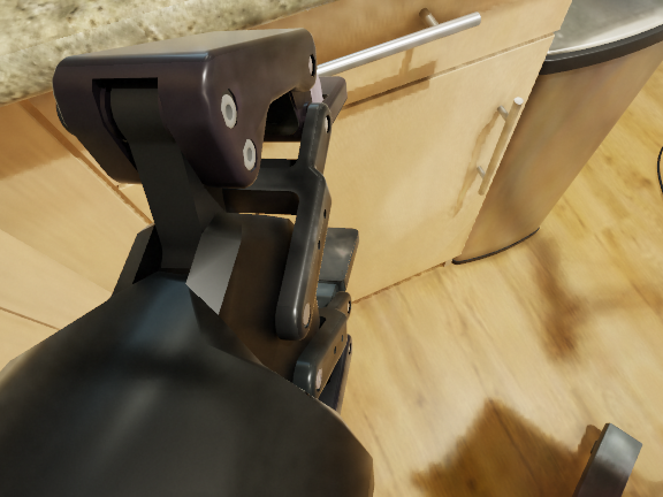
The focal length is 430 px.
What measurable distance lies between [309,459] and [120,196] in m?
0.41

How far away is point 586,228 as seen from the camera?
1072 millimetres

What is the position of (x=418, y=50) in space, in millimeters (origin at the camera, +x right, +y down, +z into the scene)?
(80, -182, 390)

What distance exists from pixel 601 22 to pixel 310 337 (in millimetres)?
584

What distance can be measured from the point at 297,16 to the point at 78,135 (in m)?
0.29

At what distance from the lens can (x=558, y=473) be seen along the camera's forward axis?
85.5 cm

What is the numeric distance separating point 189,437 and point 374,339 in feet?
3.21

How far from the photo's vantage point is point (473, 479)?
870 millimetres

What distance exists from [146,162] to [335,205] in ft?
1.63

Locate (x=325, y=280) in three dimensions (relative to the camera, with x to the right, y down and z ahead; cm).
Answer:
(-0.2, 1.3, 17.7)

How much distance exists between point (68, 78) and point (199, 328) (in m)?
0.04

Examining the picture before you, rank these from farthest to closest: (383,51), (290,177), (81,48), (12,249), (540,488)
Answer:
(540,488) → (12,249) → (383,51) → (81,48) → (290,177)

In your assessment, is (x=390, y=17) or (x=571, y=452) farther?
(x=571, y=452)

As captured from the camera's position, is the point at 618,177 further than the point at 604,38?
Yes

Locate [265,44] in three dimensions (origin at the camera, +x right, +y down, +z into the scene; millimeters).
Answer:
(-12, -39, 83)

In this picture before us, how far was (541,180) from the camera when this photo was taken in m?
0.77

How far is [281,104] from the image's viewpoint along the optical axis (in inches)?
4.54

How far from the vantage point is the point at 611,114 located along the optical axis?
64.9 centimetres

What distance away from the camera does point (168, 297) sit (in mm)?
74

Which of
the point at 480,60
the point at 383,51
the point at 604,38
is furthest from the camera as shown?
the point at 604,38

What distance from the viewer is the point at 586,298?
3.272 feet

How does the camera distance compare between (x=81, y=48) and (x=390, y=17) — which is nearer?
(x=81, y=48)

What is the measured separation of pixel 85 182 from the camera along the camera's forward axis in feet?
1.27
